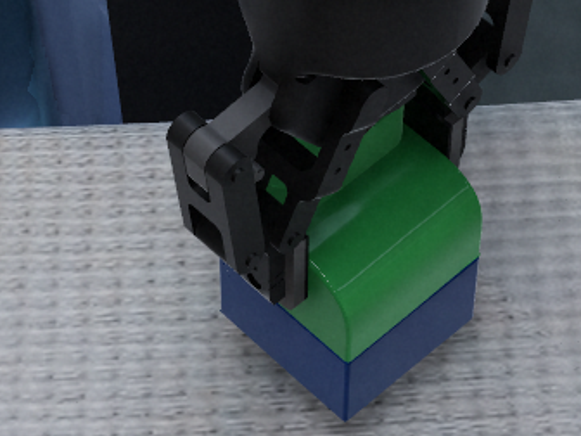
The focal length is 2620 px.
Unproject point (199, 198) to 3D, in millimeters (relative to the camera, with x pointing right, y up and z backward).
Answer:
(-27, 6, -779)

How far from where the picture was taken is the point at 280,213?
0.804 meters

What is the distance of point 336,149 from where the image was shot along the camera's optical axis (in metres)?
0.784

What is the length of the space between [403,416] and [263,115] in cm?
18.9

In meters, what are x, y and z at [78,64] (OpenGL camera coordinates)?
(-0.110, 0.080, -1.358)

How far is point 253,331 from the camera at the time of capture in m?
0.900

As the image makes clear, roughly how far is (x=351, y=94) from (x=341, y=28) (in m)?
0.049

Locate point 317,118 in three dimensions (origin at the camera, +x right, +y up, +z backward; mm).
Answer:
(8, 29, -777)

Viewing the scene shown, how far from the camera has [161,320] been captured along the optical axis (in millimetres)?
947

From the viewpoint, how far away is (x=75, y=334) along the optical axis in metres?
0.944

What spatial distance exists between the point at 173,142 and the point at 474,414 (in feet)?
0.669

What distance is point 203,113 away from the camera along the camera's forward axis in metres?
1.200

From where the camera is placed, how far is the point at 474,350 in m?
0.935

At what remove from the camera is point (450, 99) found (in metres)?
0.820

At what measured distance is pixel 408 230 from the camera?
2.775 feet

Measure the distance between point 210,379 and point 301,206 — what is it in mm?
146
